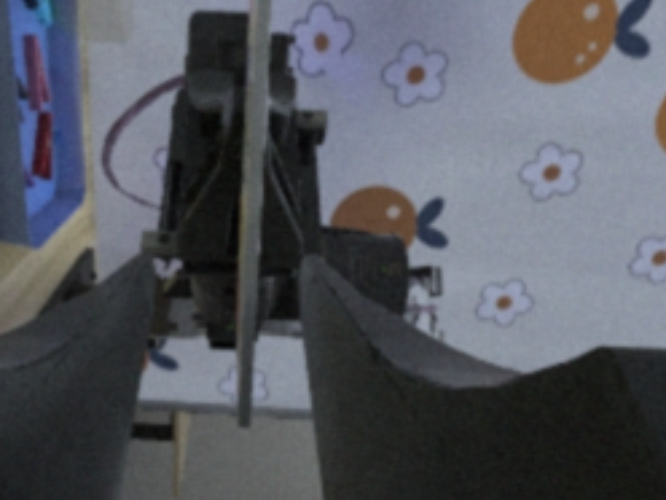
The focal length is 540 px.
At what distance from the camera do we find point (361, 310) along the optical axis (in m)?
0.103

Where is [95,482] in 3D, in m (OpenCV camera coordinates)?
(-0.044, 0.043, 0.094)

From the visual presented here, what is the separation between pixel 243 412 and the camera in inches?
5.01

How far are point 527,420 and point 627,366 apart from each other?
0.036 ft

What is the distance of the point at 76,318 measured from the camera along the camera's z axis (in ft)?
0.285

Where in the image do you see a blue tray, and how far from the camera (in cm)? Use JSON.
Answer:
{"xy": [12, 208], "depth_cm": 42.0}

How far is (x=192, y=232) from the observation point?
20.4cm

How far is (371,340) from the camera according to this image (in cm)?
8.8

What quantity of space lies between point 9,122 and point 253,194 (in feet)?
1.250

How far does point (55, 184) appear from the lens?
22.77 inches

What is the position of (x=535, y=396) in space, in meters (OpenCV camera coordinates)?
(0.014, 0.011, 0.045)

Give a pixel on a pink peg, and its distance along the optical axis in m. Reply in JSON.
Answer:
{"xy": [33, 87], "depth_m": 0.483}

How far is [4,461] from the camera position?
0.182 feet

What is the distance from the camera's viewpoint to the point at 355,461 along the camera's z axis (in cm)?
9.5

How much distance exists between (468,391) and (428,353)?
0.029 metres
